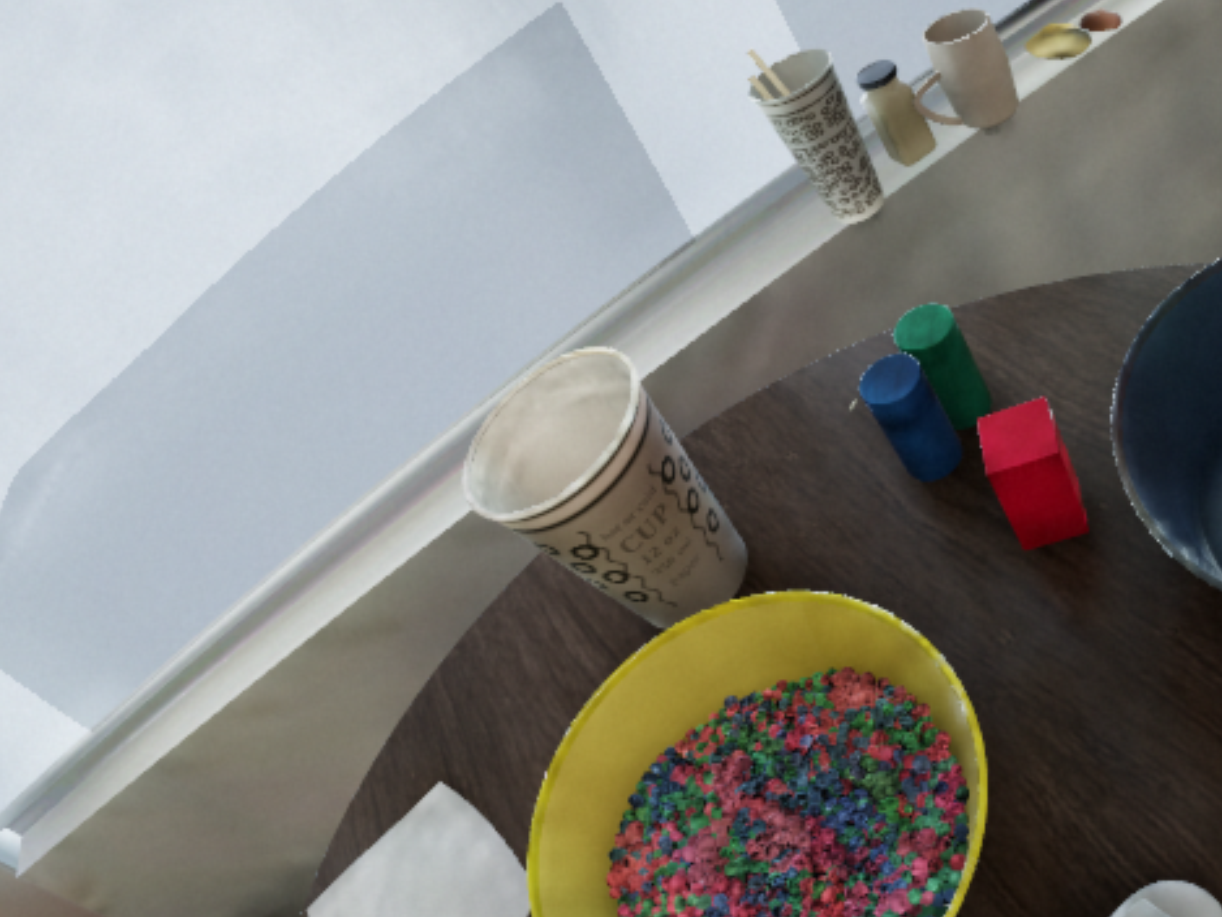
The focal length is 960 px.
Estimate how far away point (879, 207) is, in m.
0.944
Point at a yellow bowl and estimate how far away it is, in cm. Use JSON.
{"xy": [717, 649], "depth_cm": 37.2}
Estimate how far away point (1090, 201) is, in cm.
106.0
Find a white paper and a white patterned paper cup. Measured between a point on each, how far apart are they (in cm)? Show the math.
White paper: at (423, 892), depth ~ 42.4 cm
White patterned paper cup: at (670, 556), depth ~ 41.3 cm
Difference across the image ~ 21.7 cm
Depth difference = 42.4 - 41.3 = 1.1 cm
Total distance = sqrt(difference across the image**2 + depth difference**2) = sqrt(21.7**2 + 1.1**2) = 21.7 cm
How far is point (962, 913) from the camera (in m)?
0.302
